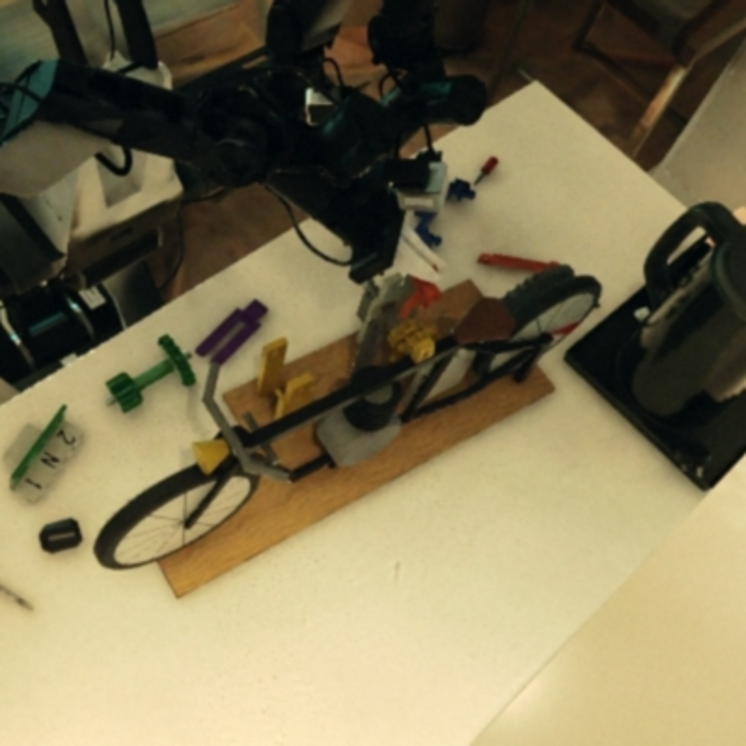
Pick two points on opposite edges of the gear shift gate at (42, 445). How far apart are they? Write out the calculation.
Physical size ≈ 9.7 cm
Edges: (11, 490), (65, 415)
Size in the image = √((65 − 11)² + (490 − 415)²) = 92 px
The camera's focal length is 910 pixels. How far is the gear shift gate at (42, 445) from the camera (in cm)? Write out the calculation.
Depth = focal length × physical size ÷ size in the image = 910 × 9.7 ÷ 92 = 95.9 cm
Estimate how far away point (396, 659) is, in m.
0.952
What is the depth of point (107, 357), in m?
1.069
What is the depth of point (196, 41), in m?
2.474
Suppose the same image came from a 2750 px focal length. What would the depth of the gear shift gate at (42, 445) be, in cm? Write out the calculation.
Depth = focal length × physical size ÷ size in the image = 2750 × 9.7 ÷ 92 = 289.9 cm
